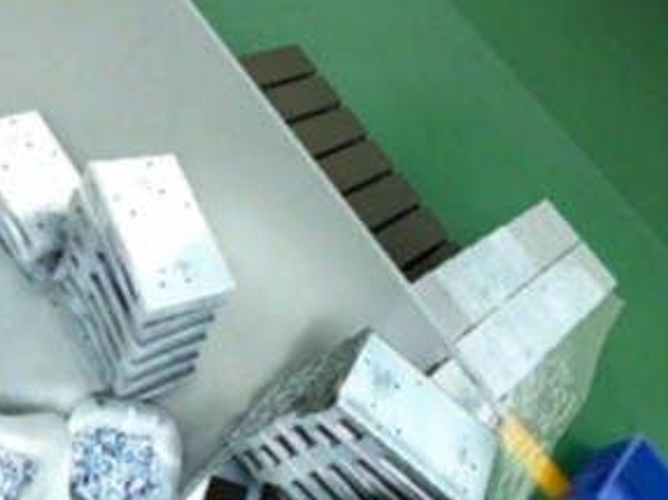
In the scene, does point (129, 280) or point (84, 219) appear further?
point (84, 219)

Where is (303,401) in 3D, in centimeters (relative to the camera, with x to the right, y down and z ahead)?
(-2.6, 12.1, 51.0)

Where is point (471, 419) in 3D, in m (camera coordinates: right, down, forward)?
(0.106, 0.136, 0.534)

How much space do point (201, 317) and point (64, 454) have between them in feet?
0.515

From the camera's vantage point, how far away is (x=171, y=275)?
47.8cm

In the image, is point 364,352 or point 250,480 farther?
point 250,480

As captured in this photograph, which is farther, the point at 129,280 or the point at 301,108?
the point at 301,108

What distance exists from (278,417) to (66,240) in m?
0.245

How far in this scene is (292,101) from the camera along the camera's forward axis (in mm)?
2008

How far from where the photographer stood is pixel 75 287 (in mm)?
547

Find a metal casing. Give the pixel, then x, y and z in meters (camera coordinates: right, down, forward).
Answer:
[436,454], at (0.073, 0.154, 0.495)

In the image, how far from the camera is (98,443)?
518 mm

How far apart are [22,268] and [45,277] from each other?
0.029 metres

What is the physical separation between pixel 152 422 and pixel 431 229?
1.606m

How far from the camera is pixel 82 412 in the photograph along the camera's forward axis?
1.654 ft

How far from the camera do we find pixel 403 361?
0.525m

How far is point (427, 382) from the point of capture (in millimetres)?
527

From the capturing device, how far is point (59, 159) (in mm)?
569
